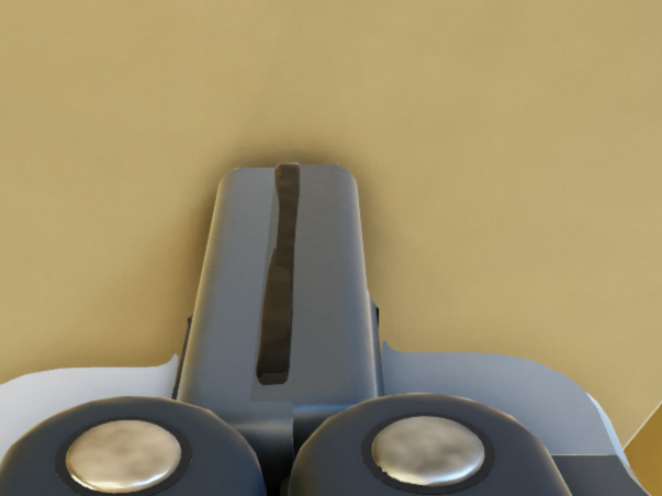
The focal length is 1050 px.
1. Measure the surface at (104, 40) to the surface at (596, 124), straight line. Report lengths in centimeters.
Roughly 4.2 centimeters
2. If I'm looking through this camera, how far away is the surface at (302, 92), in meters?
Roughly 0.084 meters
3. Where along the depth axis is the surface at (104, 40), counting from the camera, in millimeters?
Roughly 78 millimeters
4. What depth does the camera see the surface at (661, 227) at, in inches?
Roughly 3.9 inches
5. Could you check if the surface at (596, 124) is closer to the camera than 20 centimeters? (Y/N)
Y
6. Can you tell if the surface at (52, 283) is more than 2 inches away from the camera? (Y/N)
Y
